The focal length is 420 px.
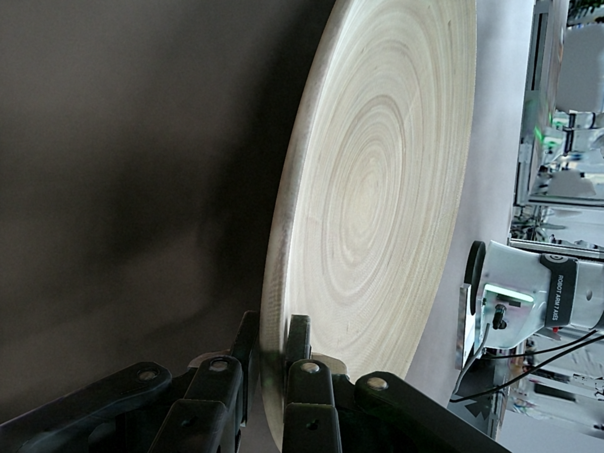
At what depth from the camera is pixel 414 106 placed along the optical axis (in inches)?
11.51

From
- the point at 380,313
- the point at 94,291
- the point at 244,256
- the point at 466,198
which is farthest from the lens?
the point at 466,198

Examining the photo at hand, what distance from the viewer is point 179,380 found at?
4.67 inches

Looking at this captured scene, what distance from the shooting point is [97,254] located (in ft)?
0.437

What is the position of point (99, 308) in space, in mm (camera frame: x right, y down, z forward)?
(-66, 27, 136)

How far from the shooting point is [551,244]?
1.321 m

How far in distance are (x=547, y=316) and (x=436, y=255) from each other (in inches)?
18.05

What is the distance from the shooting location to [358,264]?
0.274 meters

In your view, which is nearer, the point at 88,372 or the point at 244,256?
the point at 88,372

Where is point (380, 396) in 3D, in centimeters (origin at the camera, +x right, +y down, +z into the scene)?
(2.0, 4.3, 10.5)

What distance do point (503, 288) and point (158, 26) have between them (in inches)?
28.05

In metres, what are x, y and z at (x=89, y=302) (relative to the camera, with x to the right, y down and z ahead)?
(-0.068, 0.024, 0.133)

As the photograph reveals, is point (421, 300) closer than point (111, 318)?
No

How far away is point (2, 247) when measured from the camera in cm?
11.0

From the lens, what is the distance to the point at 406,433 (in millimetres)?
98

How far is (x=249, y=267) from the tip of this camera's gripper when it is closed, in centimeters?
5.0

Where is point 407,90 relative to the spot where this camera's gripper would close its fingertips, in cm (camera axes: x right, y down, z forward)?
(7.8, -13.4, 11.2)

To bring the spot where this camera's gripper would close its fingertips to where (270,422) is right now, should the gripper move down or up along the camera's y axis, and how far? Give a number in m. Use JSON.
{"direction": "down", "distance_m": 0.025}

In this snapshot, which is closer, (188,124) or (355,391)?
(355,391)

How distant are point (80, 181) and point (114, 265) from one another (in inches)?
1.19

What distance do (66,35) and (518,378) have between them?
0.785m

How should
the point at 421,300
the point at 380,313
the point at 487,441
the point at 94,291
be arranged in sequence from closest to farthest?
the point at 487,441, the point at 94,291, the point at 380,313, the point at 421,300

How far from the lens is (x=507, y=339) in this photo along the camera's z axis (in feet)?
2.470

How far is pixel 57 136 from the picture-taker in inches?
4.66

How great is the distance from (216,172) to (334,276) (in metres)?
0.100

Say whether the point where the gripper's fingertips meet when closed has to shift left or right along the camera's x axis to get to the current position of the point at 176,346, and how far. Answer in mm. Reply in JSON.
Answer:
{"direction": "left", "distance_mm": 42}
